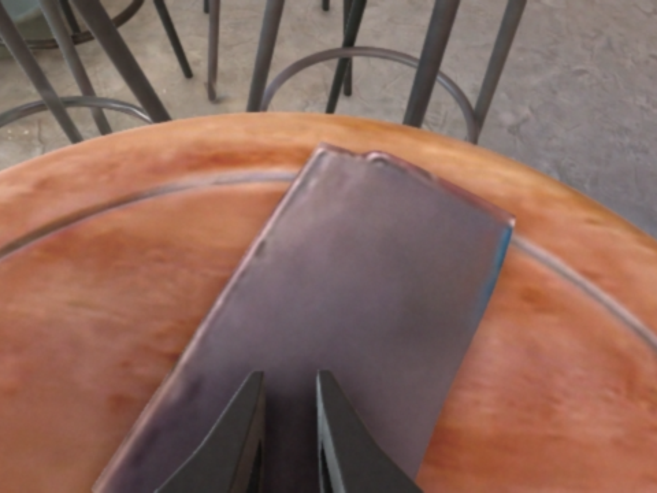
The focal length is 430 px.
Prompt: Which is further into the scene, the spot at pixel column 166, row 456 or the spot at pixel column 405, row 26?
Response: the spot at pixel column 405, row 26

Prompt: Which is further into the scene, the spot at pixel column 59, row 92 or the spot at pixel column 446, row 197?
Response: the spot at pixel column 59, row 92

Prompt: How far is the spot at pixel column 196, row 382 from me, looking through this camera?
Response: ~109 millimetres

Prompt: Let me know the depth of the spot at pixel column 67, row 249.
Response: ~123 millimetres

Prompt: Tell me the distance from the viewpoint to the spot at pixel column 401, row 384.
Response: ~113 millimetres

